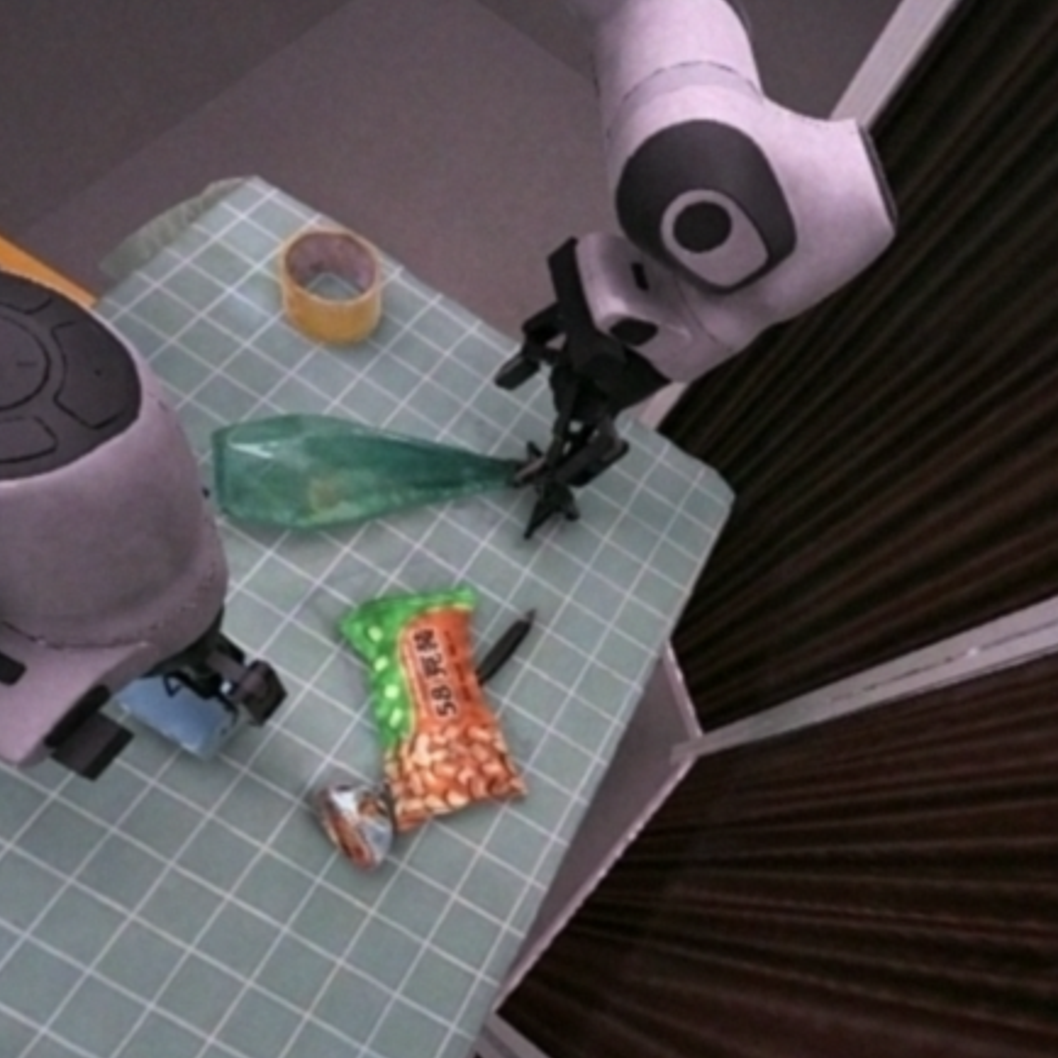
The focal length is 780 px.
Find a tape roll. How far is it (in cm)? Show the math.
Position in the image: (296, 257)
Endpoints: (329, 229), (329, 343)
Span in pixels = 343 - 229 = 114 px
Actual span ≈ 10.4 cm
Depth = focal length · actual span / span in pixels = 780 · 10.4 / 114 = 71.2 cm
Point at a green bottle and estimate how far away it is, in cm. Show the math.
Position in the image: (298, 454)
Endpoints: (362, 424), (362, 523)
Span in pixels = 523 - 424 = 99 px
Actual span ≈ 8.2 cm
Depth = focal length · actual span / span in pixels = 780 · 8.2 / 99 = 64.6 cm
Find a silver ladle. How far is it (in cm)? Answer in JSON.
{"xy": [364, 825], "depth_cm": 55.0}
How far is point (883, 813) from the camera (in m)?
0.718
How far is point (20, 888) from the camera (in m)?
0.531
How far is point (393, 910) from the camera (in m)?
0.601
